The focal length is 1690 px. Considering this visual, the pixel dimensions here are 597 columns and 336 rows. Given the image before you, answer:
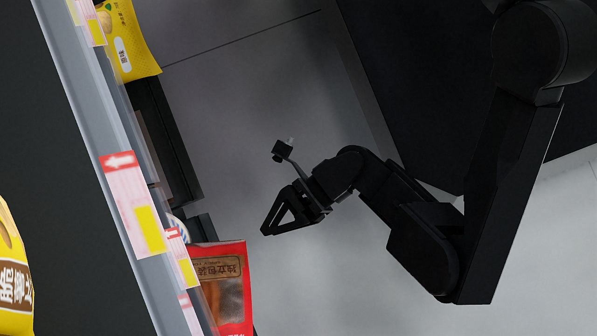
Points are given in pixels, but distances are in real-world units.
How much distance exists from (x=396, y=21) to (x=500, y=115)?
460mm

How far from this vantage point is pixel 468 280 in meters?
2.430

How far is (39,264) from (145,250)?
0.291 feet

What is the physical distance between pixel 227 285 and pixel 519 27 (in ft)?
2.305

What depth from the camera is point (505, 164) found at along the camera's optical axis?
93.02 inches

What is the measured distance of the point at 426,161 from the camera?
2.730 meters

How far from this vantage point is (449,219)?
2.521 metres

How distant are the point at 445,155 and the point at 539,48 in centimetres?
48.0

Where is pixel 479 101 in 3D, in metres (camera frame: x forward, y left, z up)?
(2.750, -0.293, 0.107)

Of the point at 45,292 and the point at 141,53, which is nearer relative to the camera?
the point at 45,292

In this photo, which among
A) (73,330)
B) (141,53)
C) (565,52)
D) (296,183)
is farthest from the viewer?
(141,53)

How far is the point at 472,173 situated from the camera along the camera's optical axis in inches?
95.06

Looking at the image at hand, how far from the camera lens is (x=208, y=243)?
8.988ft

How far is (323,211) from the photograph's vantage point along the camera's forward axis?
8.762 ft

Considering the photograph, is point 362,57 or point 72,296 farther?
point 362,57

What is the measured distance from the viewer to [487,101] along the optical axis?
2.751m

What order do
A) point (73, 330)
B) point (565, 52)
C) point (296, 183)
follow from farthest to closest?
point (296, 183) > point (565, 52) > point (73, 330)

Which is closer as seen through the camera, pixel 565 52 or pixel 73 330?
pixel 73 330

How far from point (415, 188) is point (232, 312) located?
0.367 metres

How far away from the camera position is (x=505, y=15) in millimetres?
2312

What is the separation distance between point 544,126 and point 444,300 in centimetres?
30.4

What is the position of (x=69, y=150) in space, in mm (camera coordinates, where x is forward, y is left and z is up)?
(1432, 193, 15)

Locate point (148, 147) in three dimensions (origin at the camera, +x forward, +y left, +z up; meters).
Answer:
(2.878, 0.255, 0.035)
